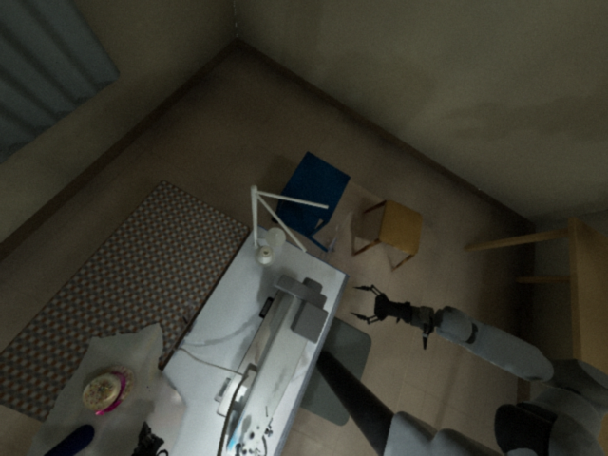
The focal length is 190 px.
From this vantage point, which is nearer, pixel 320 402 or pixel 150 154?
pixel 320 402

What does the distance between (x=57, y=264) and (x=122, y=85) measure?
4.325ft

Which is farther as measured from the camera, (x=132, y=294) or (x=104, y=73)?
(x=104, y=73)

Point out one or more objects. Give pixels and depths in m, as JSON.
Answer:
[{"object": "tan stool", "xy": [395, 221], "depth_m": 1.513}, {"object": "thread stand", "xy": [272, 237], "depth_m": 0.771}, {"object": "sewing machine", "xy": [292, 327], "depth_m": 0.609}, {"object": "cream hat-shaped pincushion", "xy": [117, 382], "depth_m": 0.611}, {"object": "navy thread cone", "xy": [68, 448], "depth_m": 0.532}]

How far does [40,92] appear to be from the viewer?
3.289ft

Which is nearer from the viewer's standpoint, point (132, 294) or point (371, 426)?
point (371, 426)

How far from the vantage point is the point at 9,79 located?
2.913 ft

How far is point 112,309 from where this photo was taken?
0.723 metres

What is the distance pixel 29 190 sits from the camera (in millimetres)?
1205

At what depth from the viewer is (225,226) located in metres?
0.898

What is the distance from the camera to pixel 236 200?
1714 mm

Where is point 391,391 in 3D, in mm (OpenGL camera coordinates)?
(723, -1348, -1583)

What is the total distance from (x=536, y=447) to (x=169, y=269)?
110.6 cm

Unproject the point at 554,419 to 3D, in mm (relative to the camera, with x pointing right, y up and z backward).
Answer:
(509, -389, -391)

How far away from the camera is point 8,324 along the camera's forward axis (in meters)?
1.181

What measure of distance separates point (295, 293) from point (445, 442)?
0.490 m

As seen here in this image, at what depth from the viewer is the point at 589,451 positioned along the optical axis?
1.084ft

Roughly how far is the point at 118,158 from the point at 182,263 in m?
1.465
